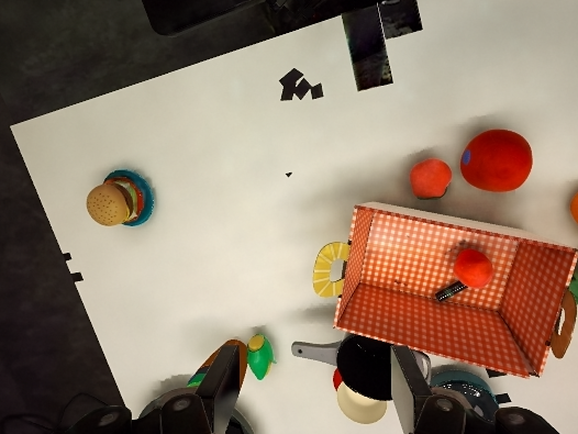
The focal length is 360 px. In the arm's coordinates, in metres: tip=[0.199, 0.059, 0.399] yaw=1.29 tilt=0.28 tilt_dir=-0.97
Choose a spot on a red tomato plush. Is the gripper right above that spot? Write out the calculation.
Red tomato plush: at (490, 162)
Spot straight below the gripper: (366, 171)
Offset right in the image ≈ 0.151 m
Offset up in the image ≈ 0.033 m
Image right, in the arm's axes = (cos(yaw), sin(yaw)) = (cos(1.29), sin(1.29)) = (0.277, 0.961)
Image up, in the arm's axes = (-sin(yaw), cos(yaw)) = (-0.961, 0.277)
Move = offset right × image right + offset up × image up = 0.151 × (0.277, 0.961) + 0.033 × (-0.961, 0.277) = (0.010, 0.154) m
Goal = tip + move = (0.199, 0.059) + (0.010, 0.154) = (0.209, 0.213) m
Length of the move = √(0.010² + 0.154²) = 0.154 m
Lined up (within 0.02 m)? 0.154 ≥ 0.02, so no
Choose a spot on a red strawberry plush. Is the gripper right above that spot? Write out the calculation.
Red strawberry plush: at (426, 180)
Spot straight below the gripper: (366, 171)
Offset right in the image ≈ 0.082 m
Offset up in the image ≈ 0.001 m
Image right, in the arm's axes = (cos(yaw), sin(yaw)) = (cos(1.29), sin(1.29)) = (0.277, 0.961)
Image up, in the arm's axes = (-sin(yaw), cos(yaw)) = (-0.961, 0.277)
Move = offset right × image right + offset up × image up = 0.082 × (0.277, 0.961) + 0.001 × (-0.961, 0.277) = (0.022, 0.079) m
Goal = tip + move = (0.199, 0.059) + (0.022, 0.079) = (0.221, 0.138) m
Length of the move = √(0.022² + 0.079²) = 0.082 m
Lined up (within 0.02 m)? 0.082 ≥ 0.02, so no
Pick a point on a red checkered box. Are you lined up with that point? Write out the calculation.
Red checkered box: at (381, 274)
Spot straight below the gripper: (366, 171)
Offset right in the image ≈ 0.029 m
Offset up in the image ≈ -0.158 m
Image right, in the arm's axes = (cos(yaw), sin(yaw)) = (cos(1.29), sin(1.29)) = (0.277, 0.961)
Image up, in the arm's axes = (-sin(yaw), cos(yaw)) = (-0.961, 0.277)
Move = offset right × image right + offset up × image up = 0.029 × (0.277, 0.961) + (-0.158) × (-0.961, 0.277) = (0.160, -0.016) m
Goal = tip + move = (0.199, 0.059) + (0.160, -0.016) = (0.359, 0.043) m
Length of the move = √(0.160² + (-0.016)²) = 0.161 m
Lined up (within 0.02 m)? 0.161 ≥ 0.02, so no
